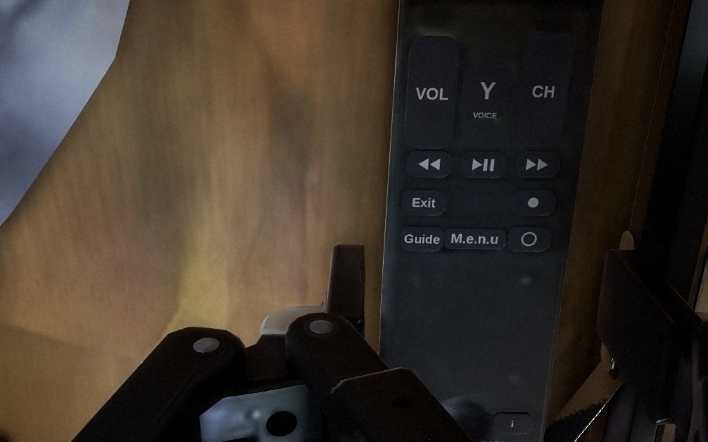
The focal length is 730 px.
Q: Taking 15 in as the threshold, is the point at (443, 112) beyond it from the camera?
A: nope
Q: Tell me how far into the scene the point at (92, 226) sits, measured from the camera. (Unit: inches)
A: Depth: 7.6 in.
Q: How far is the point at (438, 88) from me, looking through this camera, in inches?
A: 6.4 in, roughly.
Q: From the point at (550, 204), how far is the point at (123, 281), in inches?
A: My estimate is 4.5 in.
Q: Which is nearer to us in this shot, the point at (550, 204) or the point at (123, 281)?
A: The point at (550, 204) sits closer.
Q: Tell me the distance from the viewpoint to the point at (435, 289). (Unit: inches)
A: 7.0 in, roughly.
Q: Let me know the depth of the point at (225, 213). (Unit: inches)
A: Its depth is about 7.6 in.
